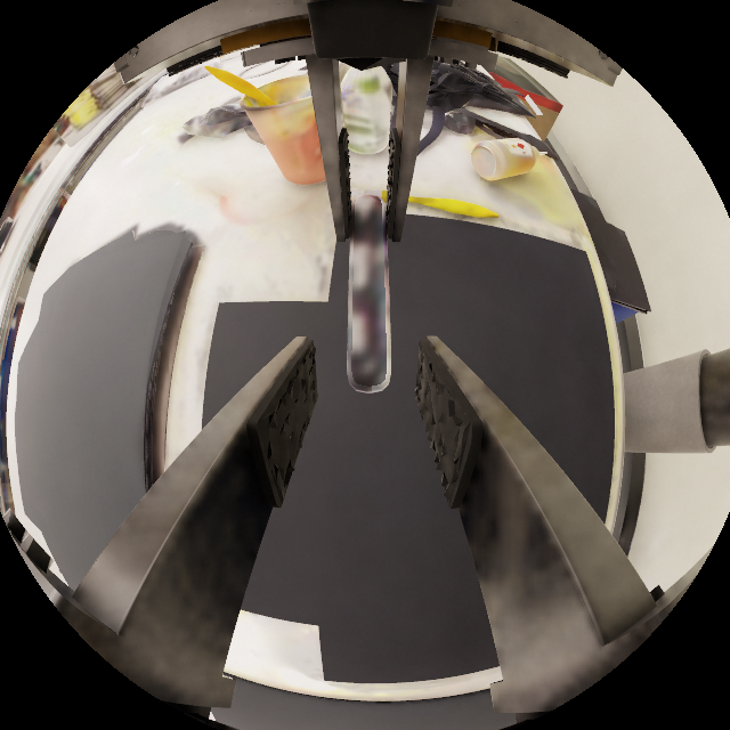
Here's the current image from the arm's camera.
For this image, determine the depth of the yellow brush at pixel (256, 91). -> Roughly 182 millimeters from the viewpoint.
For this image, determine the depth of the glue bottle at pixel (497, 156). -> Roughly 256 millimeters from the viewpoint.
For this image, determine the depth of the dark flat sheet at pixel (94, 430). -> Roughly 218 millimeters from the viewpoint.
